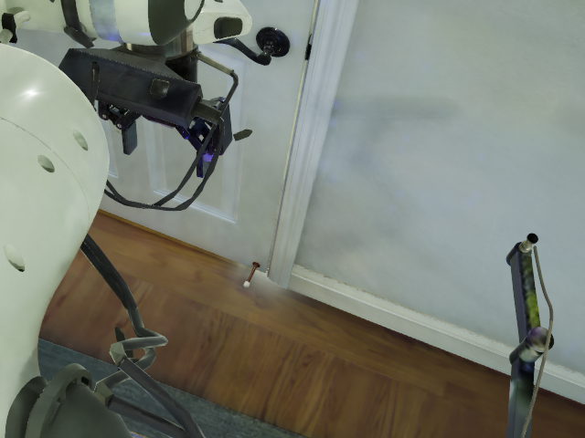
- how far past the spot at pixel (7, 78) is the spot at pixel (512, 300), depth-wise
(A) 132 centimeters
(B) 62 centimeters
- A
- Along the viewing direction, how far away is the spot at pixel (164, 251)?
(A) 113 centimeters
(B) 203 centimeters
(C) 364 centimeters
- B
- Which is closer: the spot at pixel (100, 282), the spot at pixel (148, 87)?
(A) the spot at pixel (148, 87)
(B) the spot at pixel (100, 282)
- A
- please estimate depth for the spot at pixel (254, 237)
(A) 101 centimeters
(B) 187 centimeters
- B
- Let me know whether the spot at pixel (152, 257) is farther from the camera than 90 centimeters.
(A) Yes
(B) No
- A
